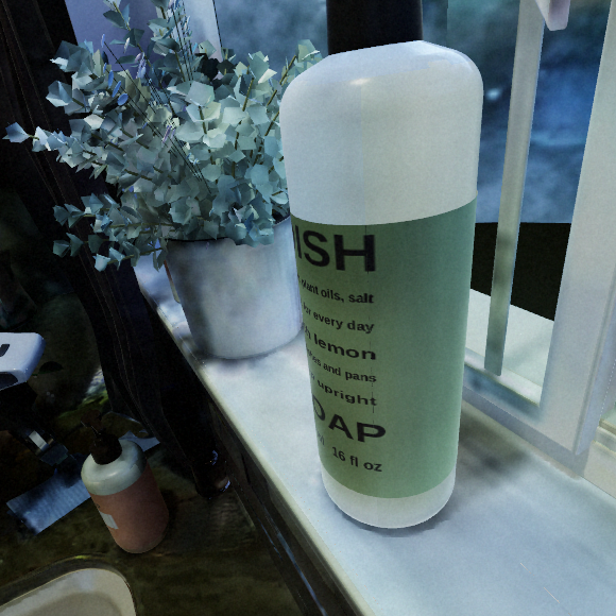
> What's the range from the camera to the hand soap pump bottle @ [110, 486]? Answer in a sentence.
It's 17.6 inches away.
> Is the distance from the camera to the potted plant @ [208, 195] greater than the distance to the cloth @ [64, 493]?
No.
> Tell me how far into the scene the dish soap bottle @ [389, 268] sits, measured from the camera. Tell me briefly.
5.4 inches from the camera.
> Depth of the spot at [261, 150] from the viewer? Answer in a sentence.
The camera is 11.7 inches from the spot at [261, 150].
